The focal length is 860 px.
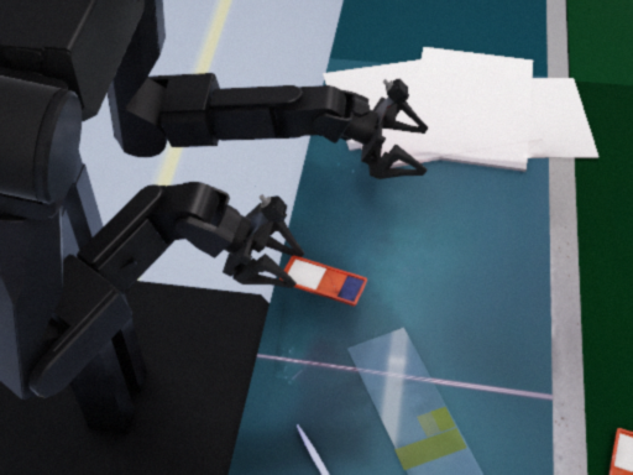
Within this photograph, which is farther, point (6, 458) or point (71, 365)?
point (6, 458)

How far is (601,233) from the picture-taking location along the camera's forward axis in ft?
4.616

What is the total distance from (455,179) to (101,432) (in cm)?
85.5

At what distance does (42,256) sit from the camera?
98.8 centimetres

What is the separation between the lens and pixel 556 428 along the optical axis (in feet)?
3.857

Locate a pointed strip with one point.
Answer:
(309, 448)

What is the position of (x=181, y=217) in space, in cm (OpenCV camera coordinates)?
(-18.8, -2.8, 119.1)

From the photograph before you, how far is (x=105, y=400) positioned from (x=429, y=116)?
79.9 cm

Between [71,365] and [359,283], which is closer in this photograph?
[71,365]

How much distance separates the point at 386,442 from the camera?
45.78 inches

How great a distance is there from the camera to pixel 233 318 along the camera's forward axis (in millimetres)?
1881

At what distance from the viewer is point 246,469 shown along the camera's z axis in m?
1.138

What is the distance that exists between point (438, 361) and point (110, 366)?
627 mm

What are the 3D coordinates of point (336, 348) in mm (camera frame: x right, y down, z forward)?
(30, 162, 1259)

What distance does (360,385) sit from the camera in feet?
4.001

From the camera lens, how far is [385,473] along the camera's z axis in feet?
3.722

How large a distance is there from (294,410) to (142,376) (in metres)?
0.659

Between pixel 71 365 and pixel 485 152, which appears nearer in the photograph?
pixel 71 365
